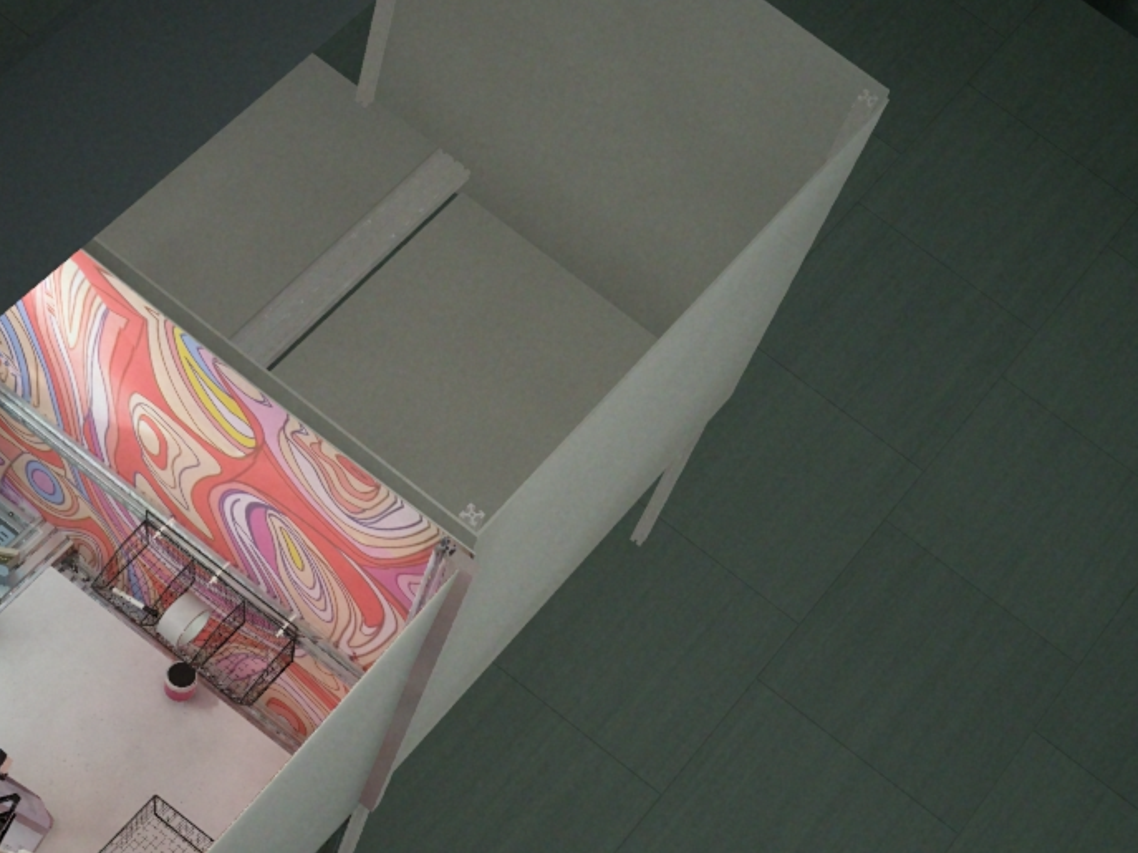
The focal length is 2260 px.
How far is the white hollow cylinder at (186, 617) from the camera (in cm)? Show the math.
Actual size ≈ 9.2 cm
Edges: (167, 639), (201, 600)
Size in pixels = √((201 − 167)² + (639 − 600)²) = 52 px
Depth = focal length × actual size ÷ size in pixels = 2260 × 9.2 ÷ 52 = 399.8 cm
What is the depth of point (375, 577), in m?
3.691
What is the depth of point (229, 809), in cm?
417.8
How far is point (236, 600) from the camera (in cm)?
409.8
